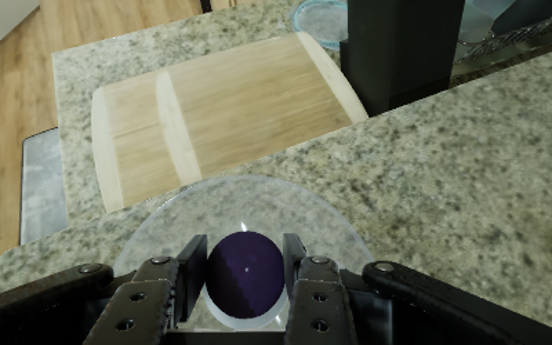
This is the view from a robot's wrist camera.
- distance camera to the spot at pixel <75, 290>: 6.4 centimeters
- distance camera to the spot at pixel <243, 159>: 42.7 centimeters
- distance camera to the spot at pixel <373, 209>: 31.2 centimeters
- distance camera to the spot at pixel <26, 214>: 57.3 centimeters
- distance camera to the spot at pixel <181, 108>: 45.6 centimeters
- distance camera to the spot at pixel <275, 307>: 13.2 centimeters
